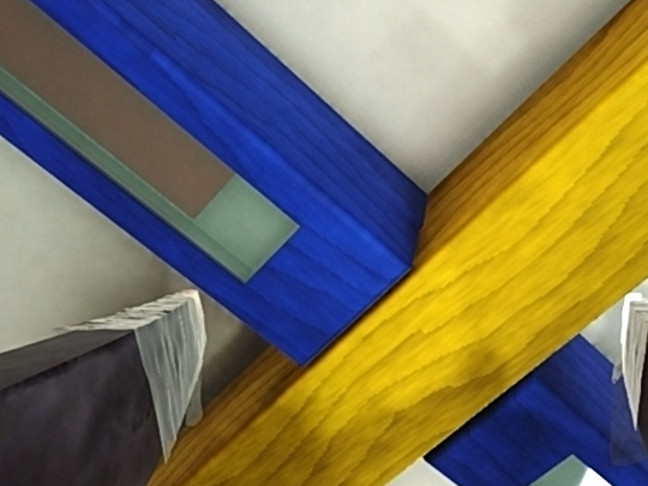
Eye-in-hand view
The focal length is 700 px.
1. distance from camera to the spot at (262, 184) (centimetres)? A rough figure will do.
Around 10 centimetres
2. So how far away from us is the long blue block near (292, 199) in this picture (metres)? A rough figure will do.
Around 0.10 metres
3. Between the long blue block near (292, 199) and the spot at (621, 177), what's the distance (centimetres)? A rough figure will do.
Around 5 centimetres
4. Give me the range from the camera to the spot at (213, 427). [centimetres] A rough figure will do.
Around 15 centimetres
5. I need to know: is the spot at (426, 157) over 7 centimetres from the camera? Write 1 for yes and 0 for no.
1
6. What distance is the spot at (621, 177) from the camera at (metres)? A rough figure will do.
Around 0.09 metres
